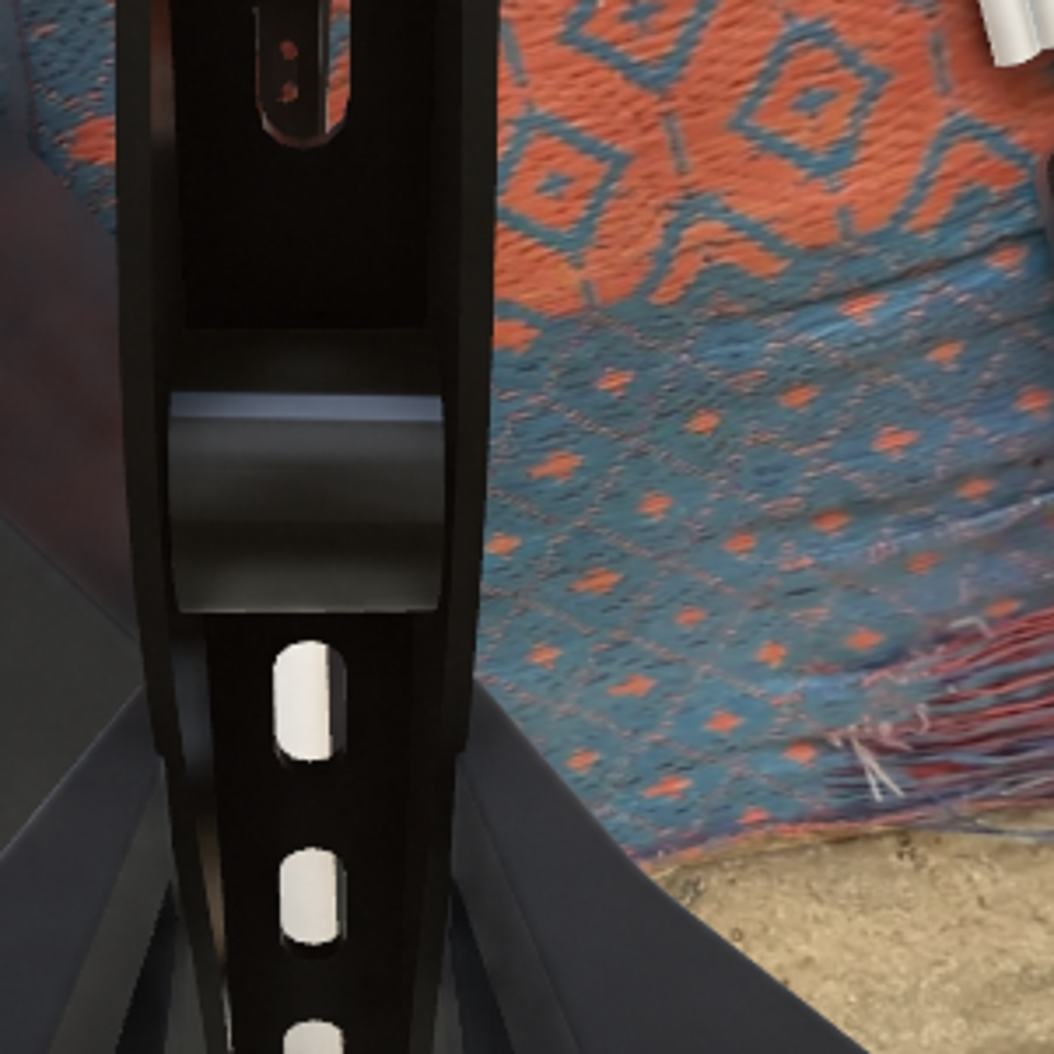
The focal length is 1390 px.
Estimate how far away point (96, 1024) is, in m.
0.068
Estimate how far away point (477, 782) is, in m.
0.084
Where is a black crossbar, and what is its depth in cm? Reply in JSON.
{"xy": [313, 309], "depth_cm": 9.2}
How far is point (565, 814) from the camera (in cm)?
8.0
